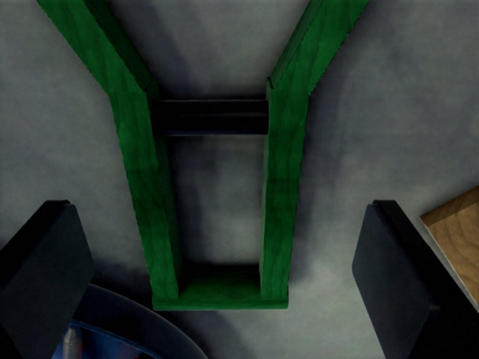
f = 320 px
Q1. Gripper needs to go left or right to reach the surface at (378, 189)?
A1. Right

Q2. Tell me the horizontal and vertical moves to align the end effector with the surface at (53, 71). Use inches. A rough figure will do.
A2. 2 inches to the left / 2 inches up

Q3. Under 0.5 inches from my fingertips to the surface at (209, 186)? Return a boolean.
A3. False

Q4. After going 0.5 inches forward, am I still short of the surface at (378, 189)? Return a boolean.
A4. True

